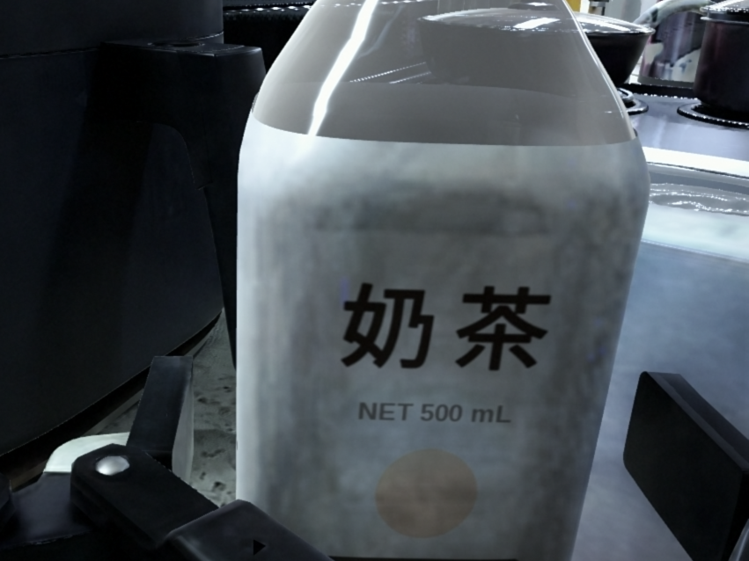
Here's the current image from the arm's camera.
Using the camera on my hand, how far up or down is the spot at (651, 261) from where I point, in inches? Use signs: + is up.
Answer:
+0.8
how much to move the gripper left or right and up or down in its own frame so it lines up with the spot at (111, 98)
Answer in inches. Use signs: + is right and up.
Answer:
-3.4, +1.6
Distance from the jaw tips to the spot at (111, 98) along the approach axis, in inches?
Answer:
5.8
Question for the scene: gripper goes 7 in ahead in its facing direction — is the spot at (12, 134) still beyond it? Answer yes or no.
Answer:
No
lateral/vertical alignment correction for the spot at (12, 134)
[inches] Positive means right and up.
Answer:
-4.4, +1.3
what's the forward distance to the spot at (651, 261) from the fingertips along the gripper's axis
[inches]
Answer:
0.7
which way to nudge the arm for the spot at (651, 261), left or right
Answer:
right
